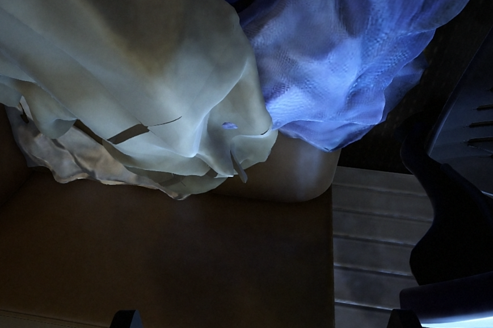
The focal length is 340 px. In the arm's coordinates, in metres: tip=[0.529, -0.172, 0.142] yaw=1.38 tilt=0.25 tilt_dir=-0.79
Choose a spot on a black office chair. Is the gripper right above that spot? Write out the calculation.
Black office chair: pixel (476, 235)
Where the gripper would land: (296, 52)
Error right in the picture ≈ 0.161 m
Error up in the picture ≈ -0.102 m
Picture right, in the arm's axes = (cos(yaw), sin(yaw)) = (cos(1.38), sin(1.38)) = (0.190, 0.982)
Picture up, in the arm's axes = (-sin(yaw), cos(yaw)) = (-0.982, 0.190)
Move = error right × picture right + error up × picture up = 0.161 × (0.190, 0.982) + (-0.102) × (-0.982, 0.190) = (0.131, 0.139) m
New position = tip + move = (0.529, -0.172) + (0.131, 0.139) = (0.660, -0.033) m
Length of the move = √(0.131² + 0.139²) = 0.191 m
Lined up (within 0.02 m)? 0.191 ≥ 0.02, so no
